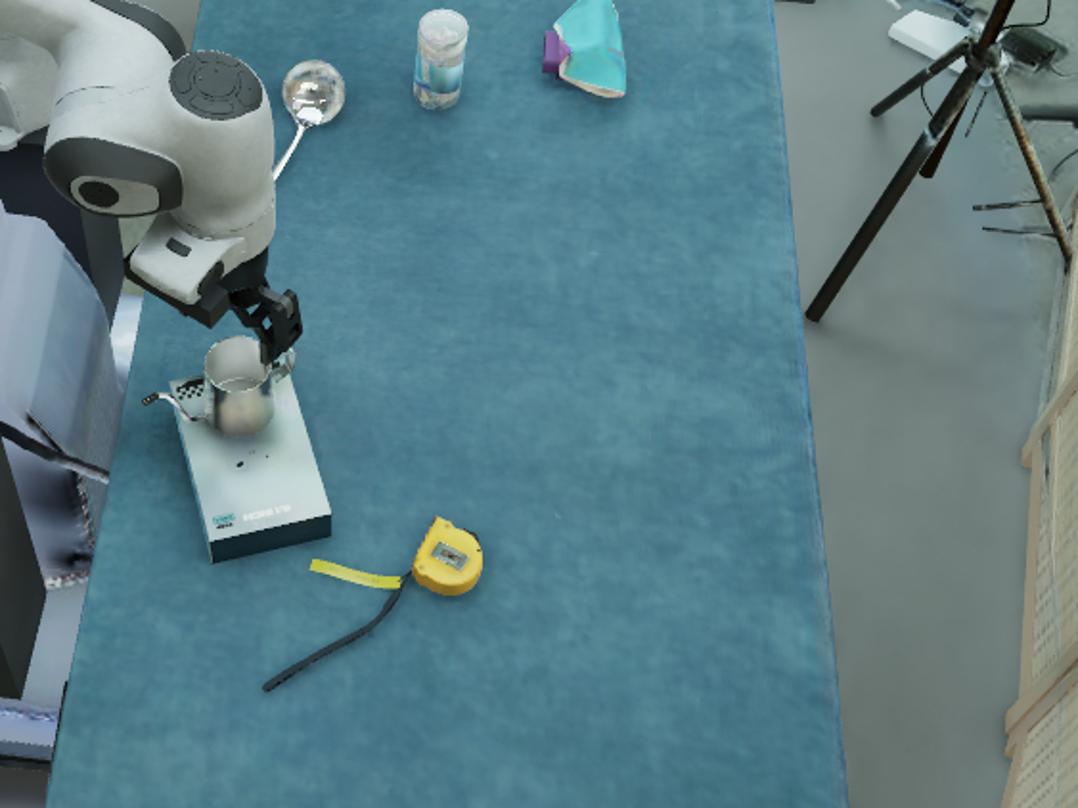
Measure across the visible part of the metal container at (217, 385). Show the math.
True size ≈ 8.7 cm
Endpoints: (206, 419), (234, 336)
Size in the image = √((234 − 206)² + (419 − 336)²) = 88 px
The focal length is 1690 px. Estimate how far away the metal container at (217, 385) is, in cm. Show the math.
Depth = focal length × true size / size in the image = 1690 × 8.7 / 88 = 167.1 cm
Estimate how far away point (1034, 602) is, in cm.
236.3
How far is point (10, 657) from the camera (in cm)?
193.1
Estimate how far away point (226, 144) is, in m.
1.272
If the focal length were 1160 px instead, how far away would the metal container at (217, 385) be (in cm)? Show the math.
Depth = focal length × true size / size in the image = 1160 × 8.7 / 88 = 114.7 cm
